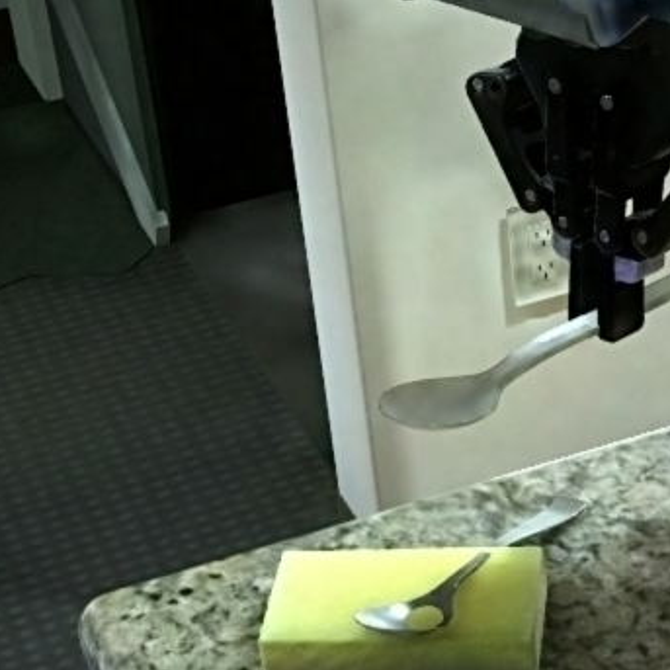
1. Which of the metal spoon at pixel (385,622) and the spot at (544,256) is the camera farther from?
spot at (544,256)
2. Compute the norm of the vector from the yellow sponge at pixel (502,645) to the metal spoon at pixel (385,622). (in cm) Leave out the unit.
4.9
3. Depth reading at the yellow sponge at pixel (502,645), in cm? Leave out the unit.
98.1
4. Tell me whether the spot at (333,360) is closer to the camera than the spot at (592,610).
Nope.
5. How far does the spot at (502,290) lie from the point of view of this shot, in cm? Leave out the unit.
250.5
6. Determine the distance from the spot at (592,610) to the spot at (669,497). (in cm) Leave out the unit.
9.1
